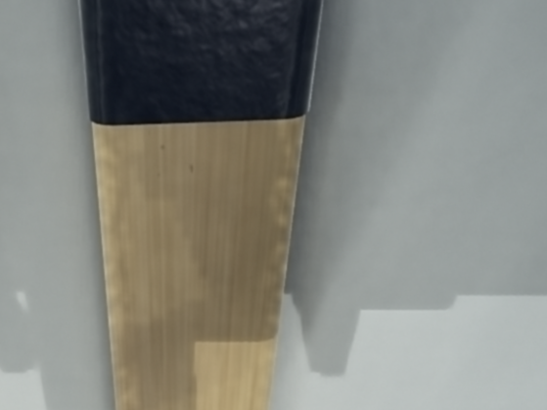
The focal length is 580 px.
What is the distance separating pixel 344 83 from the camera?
0.09 meters

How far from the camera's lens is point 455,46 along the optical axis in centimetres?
8.4

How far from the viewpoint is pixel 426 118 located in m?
0.09

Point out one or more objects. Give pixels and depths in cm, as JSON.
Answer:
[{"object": "wooden crossbar", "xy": [176, 219], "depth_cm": 8.1}]

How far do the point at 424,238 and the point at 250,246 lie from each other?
0.03 meters

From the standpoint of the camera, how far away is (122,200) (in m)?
0.08

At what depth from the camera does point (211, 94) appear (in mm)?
71

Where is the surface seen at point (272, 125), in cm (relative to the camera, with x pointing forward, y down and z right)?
(7.5, -1.0, 0.0)

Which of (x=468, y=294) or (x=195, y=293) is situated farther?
(x=468, y=294)

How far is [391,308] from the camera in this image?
0.11 m

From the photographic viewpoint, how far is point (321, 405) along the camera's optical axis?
0.12m

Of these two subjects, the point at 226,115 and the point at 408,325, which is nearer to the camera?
the point at 226,115

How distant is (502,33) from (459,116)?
0.041 ft

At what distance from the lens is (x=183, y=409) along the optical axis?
4.03 inches

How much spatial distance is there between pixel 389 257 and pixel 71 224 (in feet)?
0.18

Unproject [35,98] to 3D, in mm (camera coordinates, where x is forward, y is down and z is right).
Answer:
(80, -15, -34)
